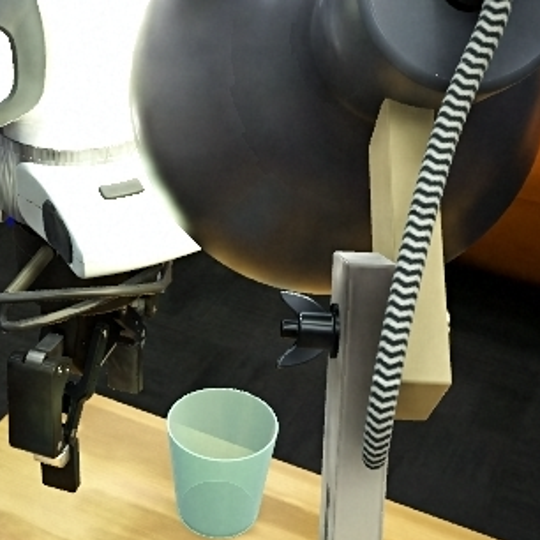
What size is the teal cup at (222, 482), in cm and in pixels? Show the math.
Actual size ≈ 10.4 cm
Opposite edges: (222, 388), (222, 538)
Size in the image = 538 - 388 = 150 px
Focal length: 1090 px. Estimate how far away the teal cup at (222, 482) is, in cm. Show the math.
Distance = focal length × actual size / size in the image = 1090 × 10.4 / 150 = 75.6 cm
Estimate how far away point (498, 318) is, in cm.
224.2
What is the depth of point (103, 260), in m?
0.488
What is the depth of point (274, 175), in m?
0.334
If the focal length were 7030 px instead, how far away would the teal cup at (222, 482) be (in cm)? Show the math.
Distance = focal length × actual size / size in the image = 7030 × 10.4 / 150 = 487.4 cm
